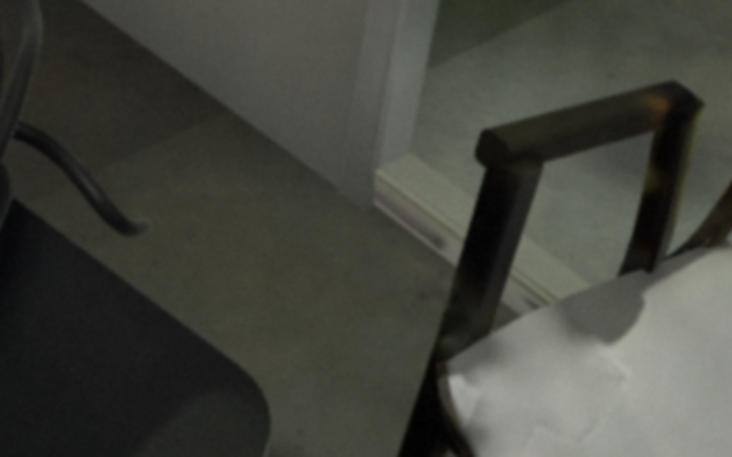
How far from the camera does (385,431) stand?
1599 millimetres

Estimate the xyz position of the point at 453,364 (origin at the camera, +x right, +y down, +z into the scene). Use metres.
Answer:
(0.068, 0.108, 1.129)

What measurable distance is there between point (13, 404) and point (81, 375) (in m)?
0.020

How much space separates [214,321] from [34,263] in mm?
1313

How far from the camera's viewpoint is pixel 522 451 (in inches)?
42.52

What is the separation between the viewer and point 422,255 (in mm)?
1837

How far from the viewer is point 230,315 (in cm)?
170.4

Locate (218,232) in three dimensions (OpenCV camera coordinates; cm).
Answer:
(-19.0, 0.5, 181.6)

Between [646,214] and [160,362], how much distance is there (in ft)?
3.082

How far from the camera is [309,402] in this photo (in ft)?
5.300

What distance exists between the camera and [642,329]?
1224 mm

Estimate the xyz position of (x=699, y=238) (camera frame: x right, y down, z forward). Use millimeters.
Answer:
(307, 10, 1356)

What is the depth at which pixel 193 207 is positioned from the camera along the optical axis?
6.058 ft

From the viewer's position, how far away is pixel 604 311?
122.1 cm

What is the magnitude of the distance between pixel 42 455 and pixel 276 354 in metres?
1.332

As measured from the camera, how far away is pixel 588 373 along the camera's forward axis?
115.8 centimetres
